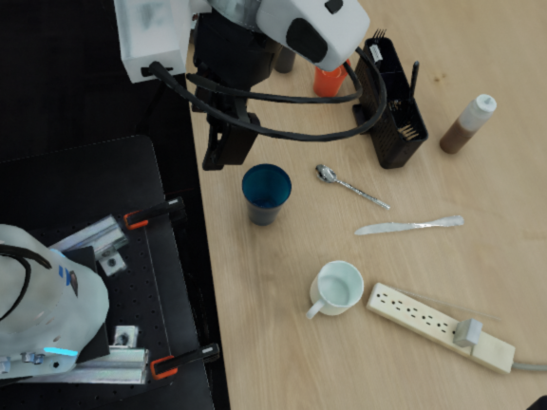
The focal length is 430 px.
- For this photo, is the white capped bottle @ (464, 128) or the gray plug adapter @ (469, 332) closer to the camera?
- the gray plug adapter
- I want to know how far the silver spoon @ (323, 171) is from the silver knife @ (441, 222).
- 10.2 inches
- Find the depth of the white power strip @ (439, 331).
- 29.9 inches
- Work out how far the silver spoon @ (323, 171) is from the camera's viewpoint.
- 35.3 inches
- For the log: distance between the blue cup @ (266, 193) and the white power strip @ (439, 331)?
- 15.7 inches
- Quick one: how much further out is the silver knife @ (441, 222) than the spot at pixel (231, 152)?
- 19.3 inches
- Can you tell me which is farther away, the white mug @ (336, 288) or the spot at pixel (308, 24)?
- the white mug @ (336, 288)
